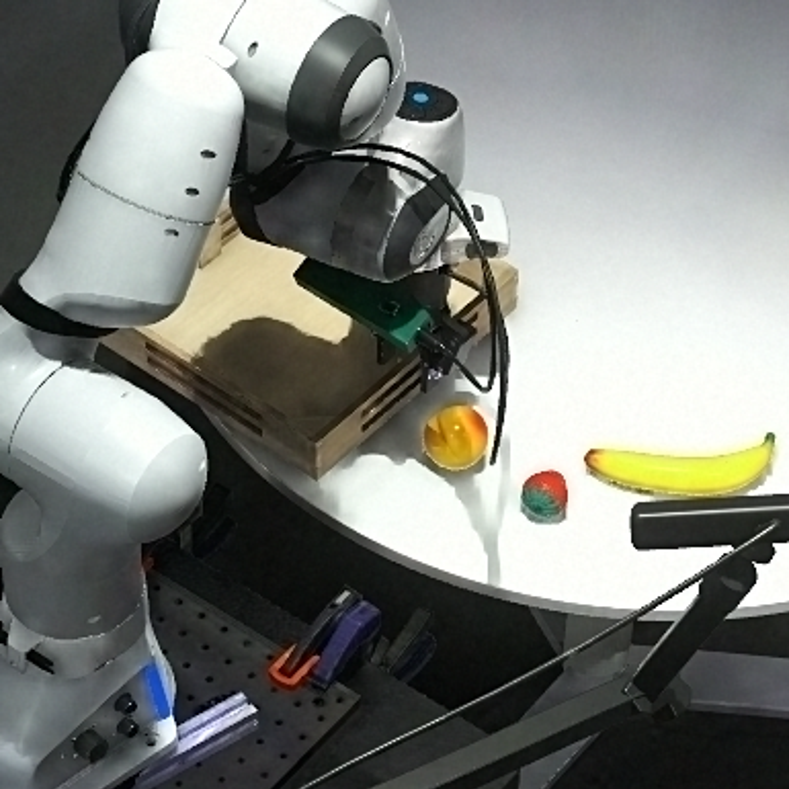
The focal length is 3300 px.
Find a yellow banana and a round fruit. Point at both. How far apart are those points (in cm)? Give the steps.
Yellow banana: at (662, 476), depth ≈ 308.8 cm
Round fruit: at (445, 441), depth ≈ 307.5 cm
Gap across the image ≈ 20.5 cm
Depth gap = 308.8 − 307.5 = 1.3 cm
Straight-line distance = √(gap across the image² + depth gap²) = √(20.5² + 1.3²) = 20.5 cm
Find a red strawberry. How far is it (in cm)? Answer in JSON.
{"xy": [535, 492], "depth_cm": 305.4}
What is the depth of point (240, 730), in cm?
277.8
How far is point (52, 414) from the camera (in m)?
2.457
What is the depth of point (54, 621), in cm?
260.8
